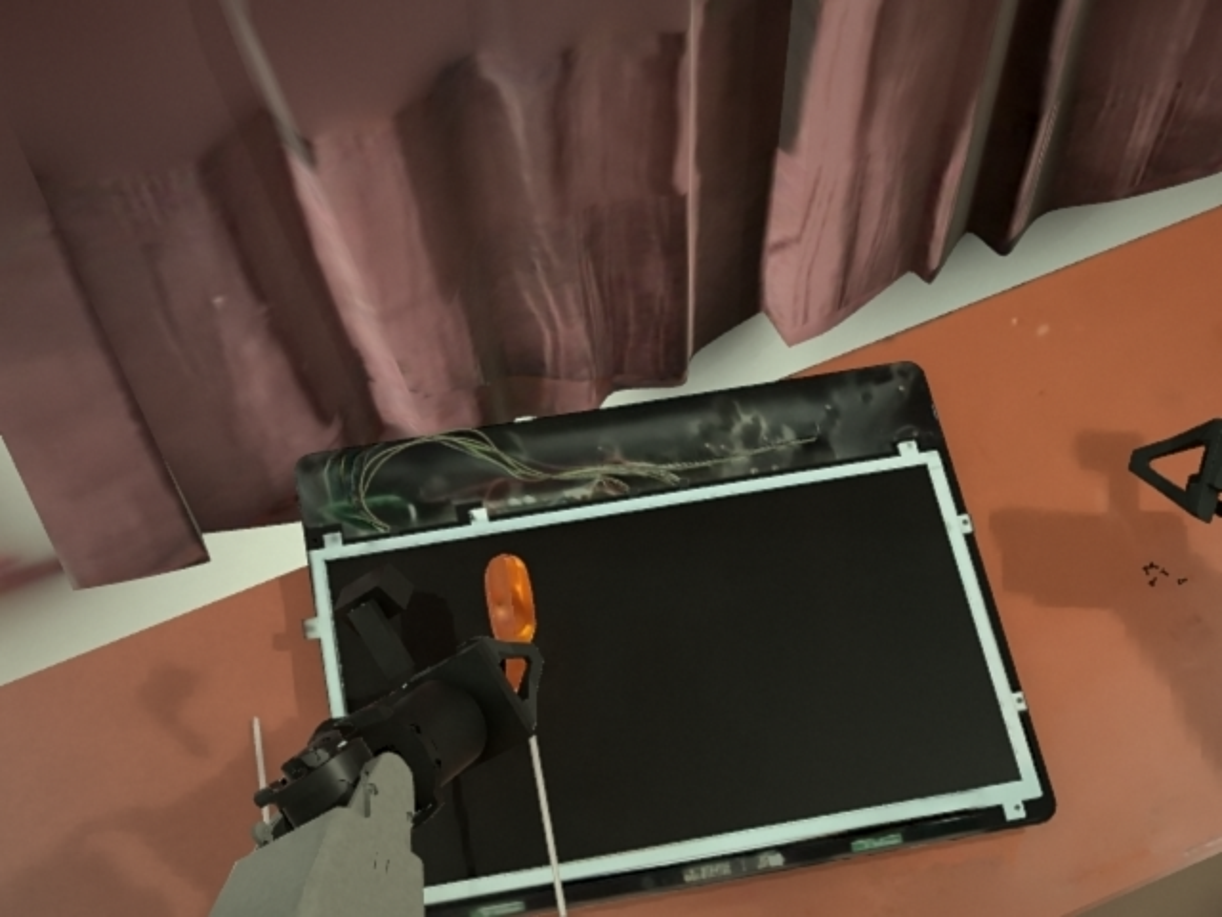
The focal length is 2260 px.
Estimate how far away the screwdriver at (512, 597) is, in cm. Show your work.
Physical span: about 3.0 cm
Opposite edges: (487, 601), (532, 595)
Span in the image = sqrt((532 - 487)^2 + (601 - 595)^2) = 45 px
Distance from the camera = focal length * physical span / span in the image = 2260 * 3.0 / 45 = 150.7 cm
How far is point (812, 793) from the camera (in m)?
1.52
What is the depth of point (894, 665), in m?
1.57
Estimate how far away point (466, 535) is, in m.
1.61
